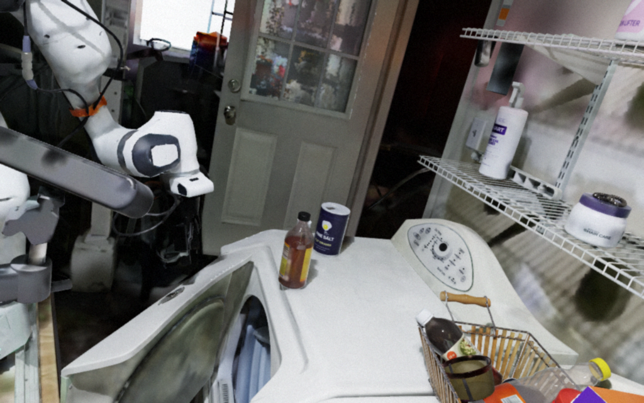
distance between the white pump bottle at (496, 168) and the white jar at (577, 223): 41.5 cm.
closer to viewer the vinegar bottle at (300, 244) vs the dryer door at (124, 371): The dryer door.
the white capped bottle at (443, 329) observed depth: 85.0 cm.
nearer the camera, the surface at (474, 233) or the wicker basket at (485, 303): The wicker basket at (485, 303).
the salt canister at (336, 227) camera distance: 128.0 cm.
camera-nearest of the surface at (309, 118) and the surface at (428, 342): The surface at (428, 342).
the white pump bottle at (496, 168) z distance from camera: 130.9 cm.
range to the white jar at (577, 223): 91.9 cm.
